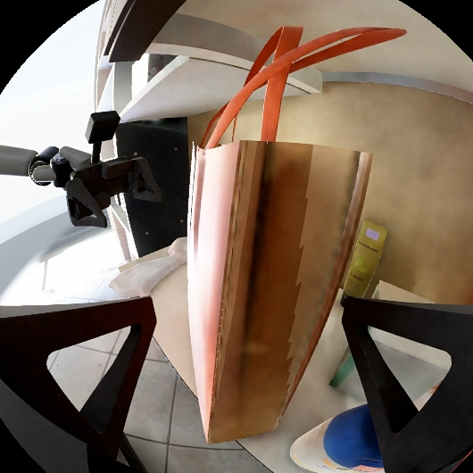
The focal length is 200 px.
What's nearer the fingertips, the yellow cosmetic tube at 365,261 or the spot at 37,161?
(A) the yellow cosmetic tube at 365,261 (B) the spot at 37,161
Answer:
(A)
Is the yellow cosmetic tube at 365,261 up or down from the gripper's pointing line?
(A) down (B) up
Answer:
(A)
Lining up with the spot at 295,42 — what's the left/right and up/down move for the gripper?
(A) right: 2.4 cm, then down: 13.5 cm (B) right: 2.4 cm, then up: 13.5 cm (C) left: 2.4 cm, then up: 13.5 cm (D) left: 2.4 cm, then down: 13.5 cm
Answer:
(B)
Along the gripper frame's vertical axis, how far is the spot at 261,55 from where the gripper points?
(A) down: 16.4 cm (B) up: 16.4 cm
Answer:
(B)
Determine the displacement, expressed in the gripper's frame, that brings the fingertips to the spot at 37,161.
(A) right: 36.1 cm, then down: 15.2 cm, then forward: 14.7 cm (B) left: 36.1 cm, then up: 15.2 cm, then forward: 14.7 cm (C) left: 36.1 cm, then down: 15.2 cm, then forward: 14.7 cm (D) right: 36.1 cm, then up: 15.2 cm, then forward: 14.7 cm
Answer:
(B)
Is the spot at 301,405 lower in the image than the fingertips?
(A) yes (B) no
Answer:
(A)
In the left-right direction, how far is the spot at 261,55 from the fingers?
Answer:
right: 0.9 cm
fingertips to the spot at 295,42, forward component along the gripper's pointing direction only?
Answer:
1.1 cm
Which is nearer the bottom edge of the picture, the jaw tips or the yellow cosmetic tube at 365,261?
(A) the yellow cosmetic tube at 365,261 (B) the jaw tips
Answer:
(B)
